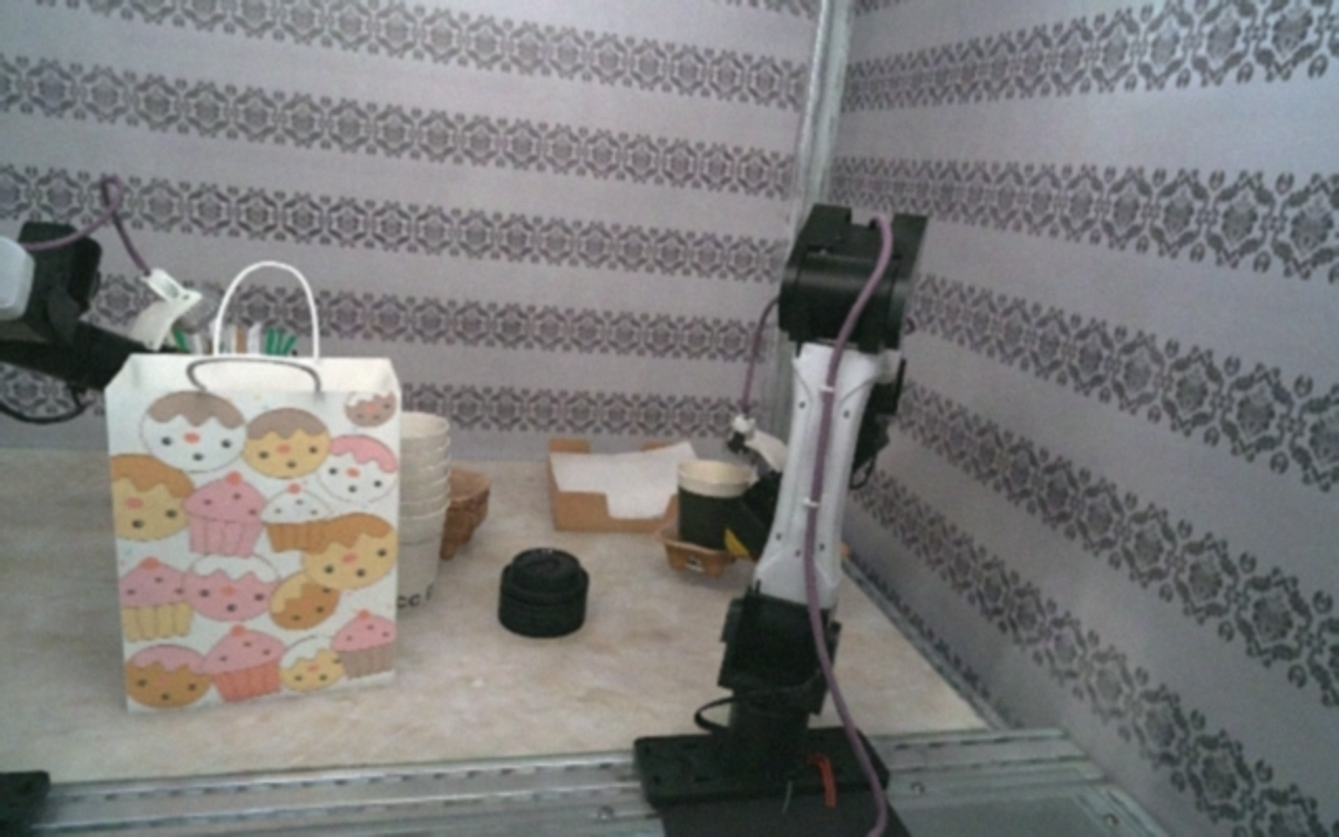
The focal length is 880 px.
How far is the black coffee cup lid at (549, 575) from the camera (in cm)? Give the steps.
Physical span ≈ 9.0 cm
Edge pixels: (500, 575), (587, 575)
Span in pixels = 587 − 500 = 87 px
Depth = focal length × physical span ÷ span in pixels = 880 × 9.0 ÷ 87 = 91.0 cm
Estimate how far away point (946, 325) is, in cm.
103.7
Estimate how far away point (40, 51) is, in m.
1.103
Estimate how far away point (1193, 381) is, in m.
0.693
